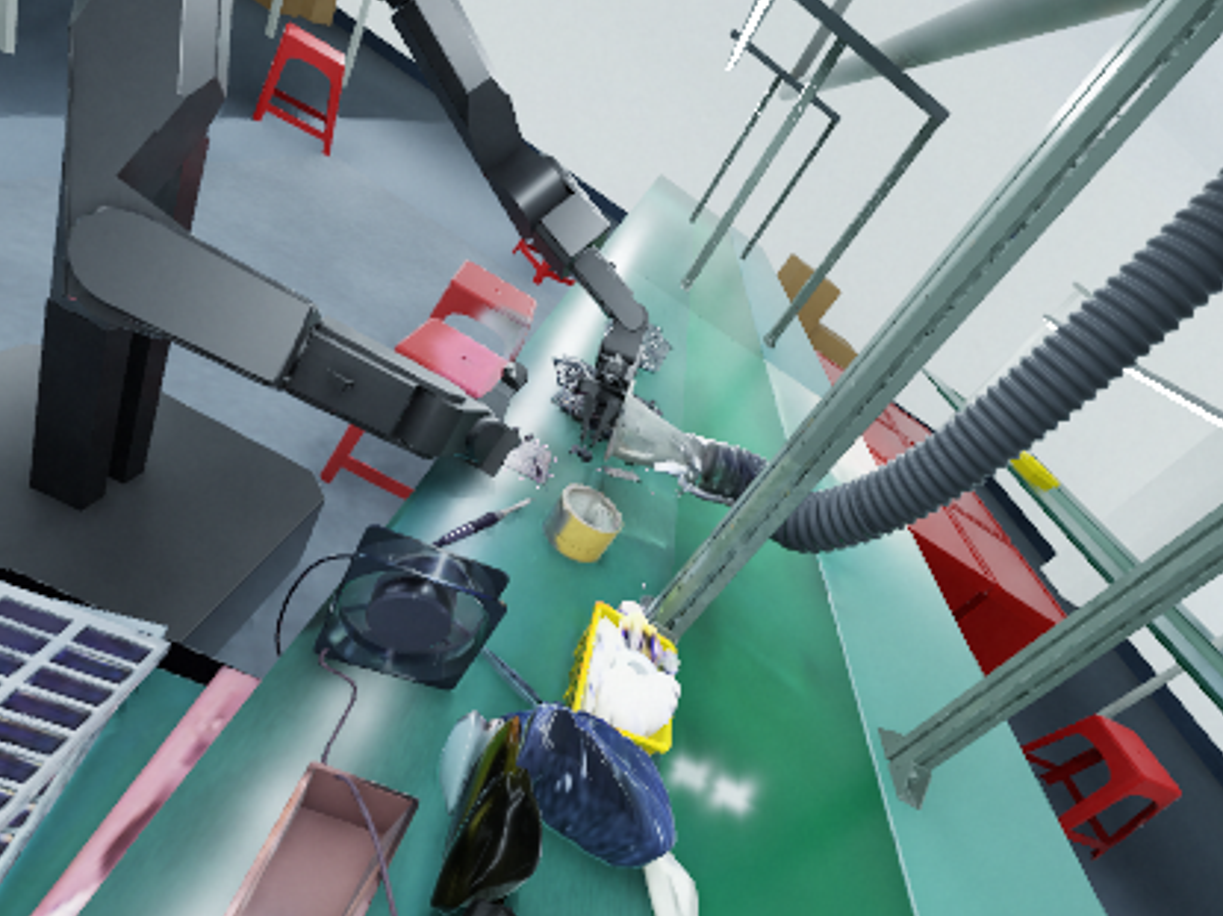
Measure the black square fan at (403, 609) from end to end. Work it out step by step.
Real span ≈ 12.9 cm
Opposite edges: (339, 586), (485, 639)
Span in pixels = √((485 - 339)² + (639 - 586)²) = 155 px
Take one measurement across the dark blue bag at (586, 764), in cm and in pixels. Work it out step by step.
Real span ≈ 15.3 cm
Opposite edges: (557, 700), (633, 868)
Span in pixels = √((633 - 557)² + (868 - 700)²) = 184 px
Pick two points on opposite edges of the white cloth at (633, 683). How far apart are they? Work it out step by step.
Real span ≈ 9.8 cm
Opposite edges: (591, 662), (677, 706)
Span in pixels = √((677 - 591)² + (706 - 662)²) = 97 px
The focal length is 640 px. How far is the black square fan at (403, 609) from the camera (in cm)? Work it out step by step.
Distance = focal length · real span / span in pixels = 640 · 12.9 / 155 = 53.3 cm
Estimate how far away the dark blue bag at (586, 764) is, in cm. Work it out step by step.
Distance = focal length · real span / span in pixels = 640 · 15.3 / 184 = 53.2 cm
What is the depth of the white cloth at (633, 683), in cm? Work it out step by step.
Distance = focal length · real span / span in pixels = 640 · 9.8 / 97 = 64.7 cm
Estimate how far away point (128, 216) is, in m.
0.501
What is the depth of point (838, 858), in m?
0.721
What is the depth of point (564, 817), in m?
0.531
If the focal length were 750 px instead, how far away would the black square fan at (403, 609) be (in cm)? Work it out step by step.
Distance = focal length · real span / span in pixels = 750 · 12.9 / 155 = 62.4 cm
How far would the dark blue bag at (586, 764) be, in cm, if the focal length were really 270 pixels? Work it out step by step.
Distance = focal length · real span / span in pixels = 270 · 15.3 / 184 = 22.5 cm
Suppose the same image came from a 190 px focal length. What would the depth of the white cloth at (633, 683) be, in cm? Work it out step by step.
Distance = focal length · real span / span in pixels = 190 · 9.8 / 97 = 19.2 cm
